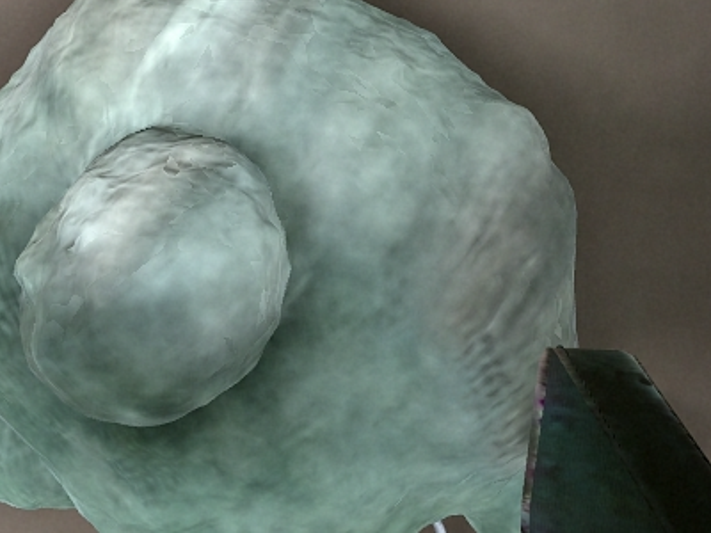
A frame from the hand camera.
Vertical misalignment, gripper frame, to the point at (447, 39): how much and which way, in centimetres?
up: 1.8cm
Would you say the point at (447, 39) is left or right of the gripper?
right
Gripper-to-point at (438, 281) alignment offset, please. (in centimetres)
right: 2.9cm / up: 0.0cm
Is the fingertip distance to the point at (580, 231) shorter than 4.6cm?
no
From the camera, how far is the point at (438, 281), in centimetres?
approximately 13.9cm
How deep is the point at (447, 39) relative to the fingertips, in the gripper's pointing direction, in centimetres?
approximately 8.5cm
